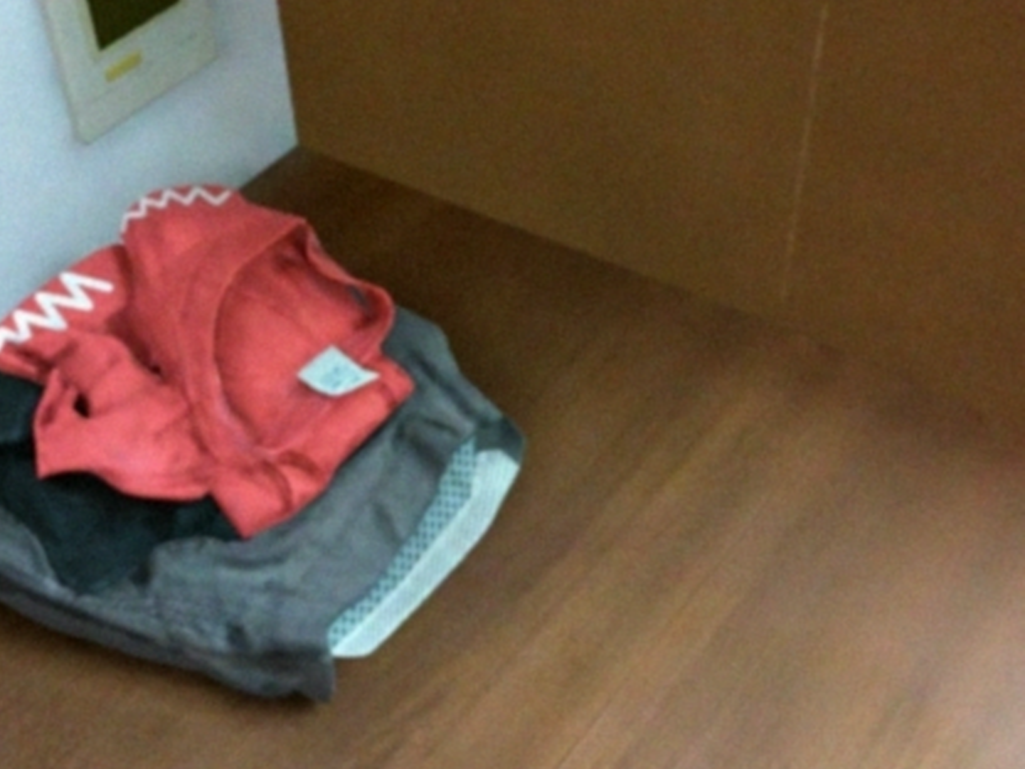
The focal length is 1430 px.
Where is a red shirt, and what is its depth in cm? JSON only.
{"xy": [205, 366], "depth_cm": 82.5}
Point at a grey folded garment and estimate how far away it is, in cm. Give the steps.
Pixel: (356, 580)
Endpoints: (12, 607), (524, 453)
Span in the image = √((524 − 12)² + (607 − 453)²) = 535 px
Actual span ≈ 30.9 cm
Depth = focal length × actual span ÷ span in the image = 1430 × 30.9 ÷ 535 = 82.6 cm
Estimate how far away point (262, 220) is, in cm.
91.4
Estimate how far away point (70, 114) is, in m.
0.968
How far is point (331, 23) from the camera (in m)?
1.076
